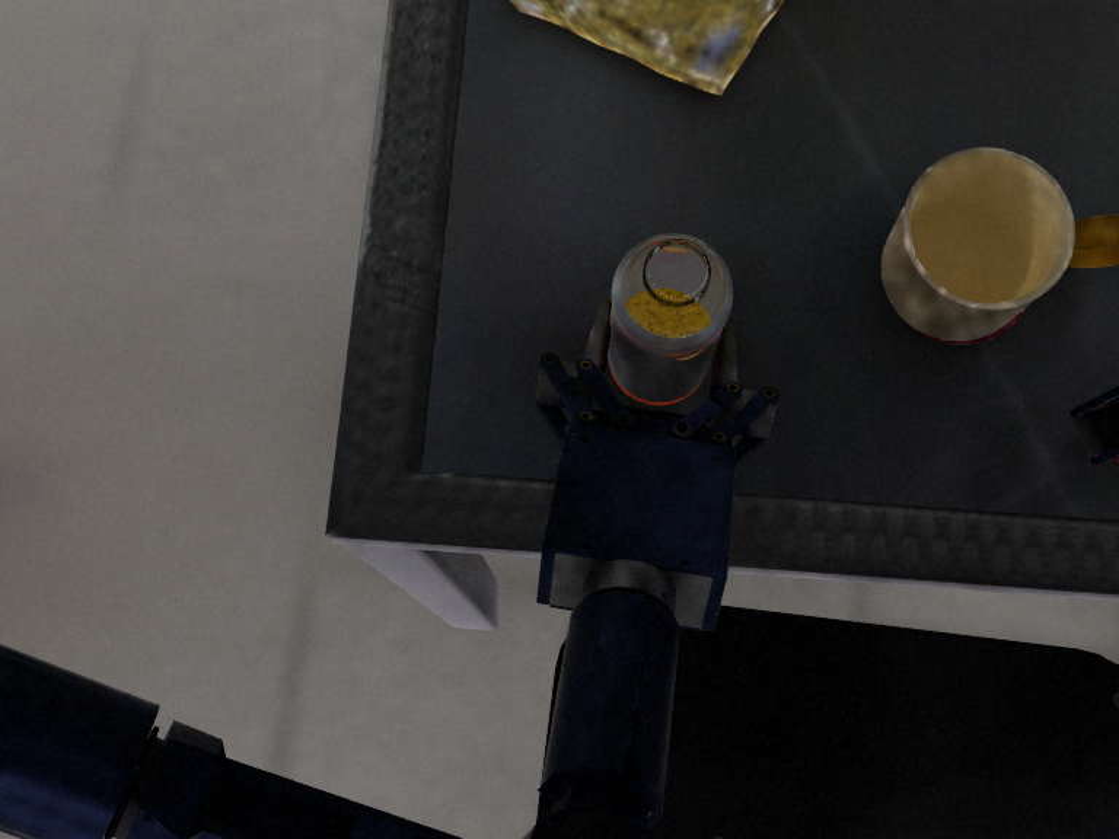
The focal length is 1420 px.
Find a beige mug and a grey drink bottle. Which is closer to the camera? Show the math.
Beige mug: at (998, 236), depth ≈ 84.1 cm
Grey drink bottle: at (656, 334), depth ≈ 68.2 cm
Comparison: 68.2 < 84.1
Answer: grey drink bottle
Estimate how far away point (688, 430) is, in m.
0.682
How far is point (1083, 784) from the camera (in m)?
1.127
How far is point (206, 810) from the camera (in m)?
0.510
